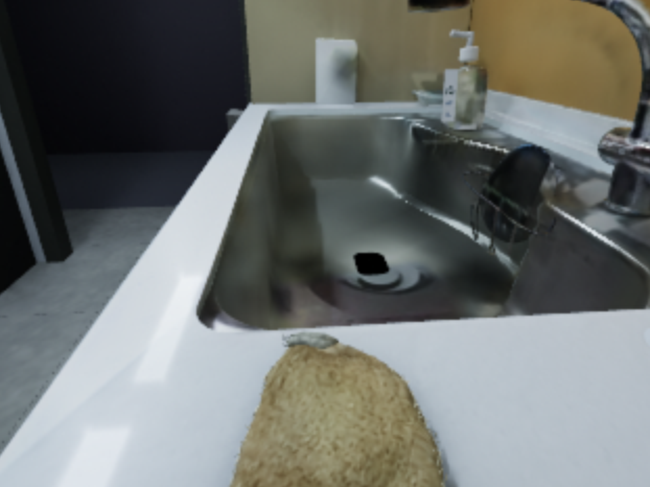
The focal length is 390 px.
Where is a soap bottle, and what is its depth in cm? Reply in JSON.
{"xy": [473, 78], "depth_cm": 80.5}
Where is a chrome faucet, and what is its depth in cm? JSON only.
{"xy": [632, 147], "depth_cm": 41.4}
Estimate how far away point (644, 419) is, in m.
0.176
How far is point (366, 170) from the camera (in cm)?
107.2
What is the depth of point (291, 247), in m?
0.757
